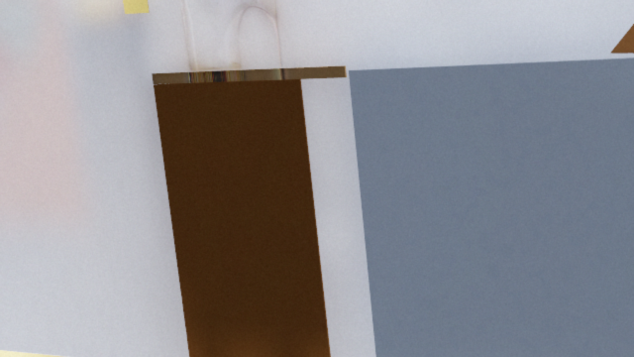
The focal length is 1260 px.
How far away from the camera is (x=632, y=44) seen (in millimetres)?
2866

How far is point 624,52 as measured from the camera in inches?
113.34

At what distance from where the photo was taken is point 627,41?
2.870m
